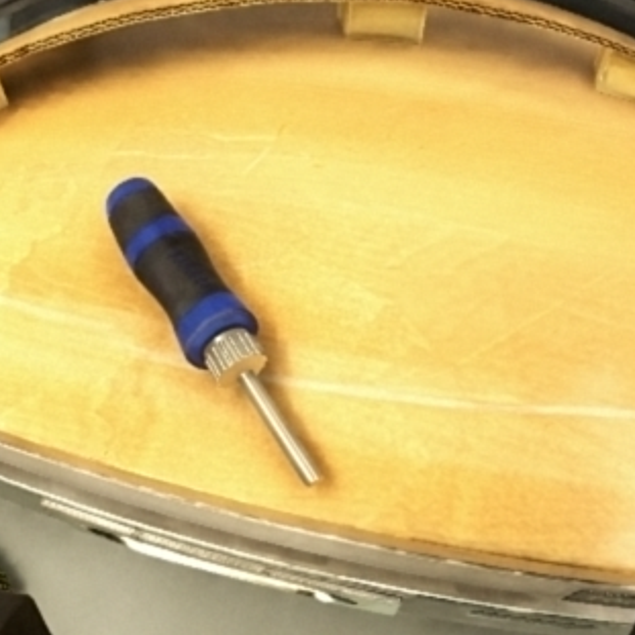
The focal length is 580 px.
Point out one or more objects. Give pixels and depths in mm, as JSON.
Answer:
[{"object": "blue screwdriver", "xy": [231, 331], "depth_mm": 228}, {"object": "drawer", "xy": [182, 550], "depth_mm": 269}]

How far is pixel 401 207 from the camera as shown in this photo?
0.303 metres

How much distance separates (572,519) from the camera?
200 millimetres

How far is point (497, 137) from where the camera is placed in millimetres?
338

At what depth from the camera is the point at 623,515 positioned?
0.652 feet

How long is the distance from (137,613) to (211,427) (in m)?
0.236

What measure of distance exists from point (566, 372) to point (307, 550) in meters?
0.142

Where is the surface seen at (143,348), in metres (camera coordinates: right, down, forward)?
(-0.080, 0.013, 0.260)

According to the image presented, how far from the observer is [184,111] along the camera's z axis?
0.372m

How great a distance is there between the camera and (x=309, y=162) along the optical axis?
32.9 cm

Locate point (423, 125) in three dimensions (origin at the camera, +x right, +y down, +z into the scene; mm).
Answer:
(65, -120, 347)

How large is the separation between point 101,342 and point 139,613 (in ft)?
0.762

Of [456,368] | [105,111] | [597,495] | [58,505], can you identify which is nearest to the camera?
[597,495]

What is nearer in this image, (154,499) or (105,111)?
(154,499)

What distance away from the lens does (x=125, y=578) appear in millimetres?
390

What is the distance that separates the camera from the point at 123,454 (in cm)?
22.9

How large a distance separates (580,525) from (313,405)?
118mm

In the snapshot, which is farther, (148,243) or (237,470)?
(148,243)
